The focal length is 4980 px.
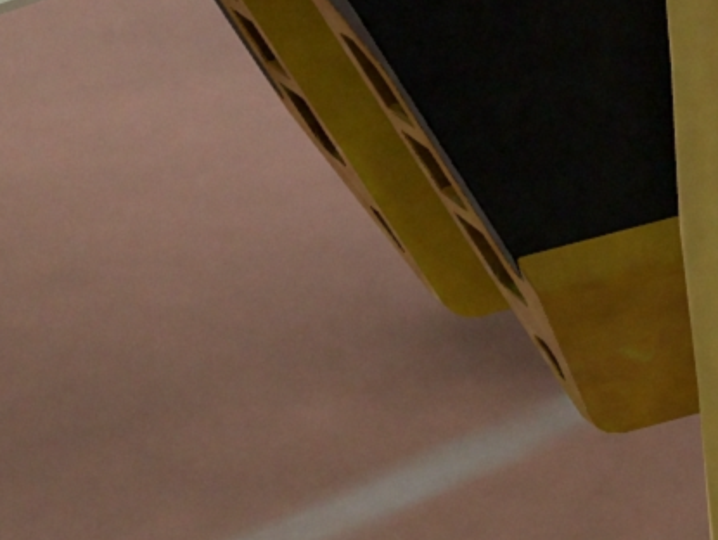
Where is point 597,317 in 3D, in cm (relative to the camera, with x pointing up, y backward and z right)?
(-0.5, -50.3, 2.4)

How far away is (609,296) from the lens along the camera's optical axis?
500 mm

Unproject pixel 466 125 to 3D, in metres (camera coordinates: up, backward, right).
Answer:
(0.014, -0.489, 0.011)

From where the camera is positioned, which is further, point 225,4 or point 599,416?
point 225,4

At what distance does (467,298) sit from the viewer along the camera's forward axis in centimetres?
57.6

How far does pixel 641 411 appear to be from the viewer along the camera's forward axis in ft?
1.719

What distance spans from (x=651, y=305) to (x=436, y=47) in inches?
1.51

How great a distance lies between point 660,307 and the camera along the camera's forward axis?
506 millimetres

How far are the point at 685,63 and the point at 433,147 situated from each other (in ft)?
0.170

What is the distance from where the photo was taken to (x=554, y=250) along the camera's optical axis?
495mm

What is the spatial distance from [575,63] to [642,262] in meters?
0.022

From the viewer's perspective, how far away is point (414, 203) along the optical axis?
0.573m

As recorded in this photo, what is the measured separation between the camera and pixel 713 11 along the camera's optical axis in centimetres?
44.7

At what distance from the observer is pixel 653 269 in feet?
1.636

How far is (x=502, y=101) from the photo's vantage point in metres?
0.489

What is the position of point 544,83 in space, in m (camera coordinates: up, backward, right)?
(0.018, -0.490, 0.018)
